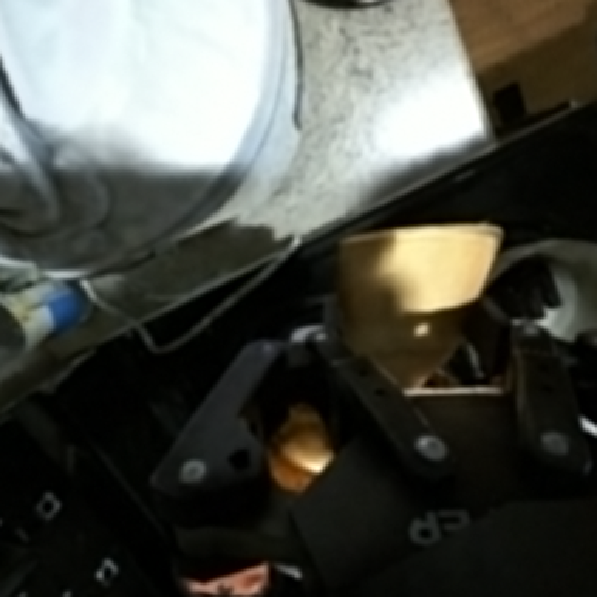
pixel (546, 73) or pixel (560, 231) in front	Pixel (560, 231)
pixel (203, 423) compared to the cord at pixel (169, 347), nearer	Pixel (203, 423)
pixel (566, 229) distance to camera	14 inches
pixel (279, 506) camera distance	3 inches
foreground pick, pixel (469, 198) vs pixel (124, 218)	Pixel (124, 218)
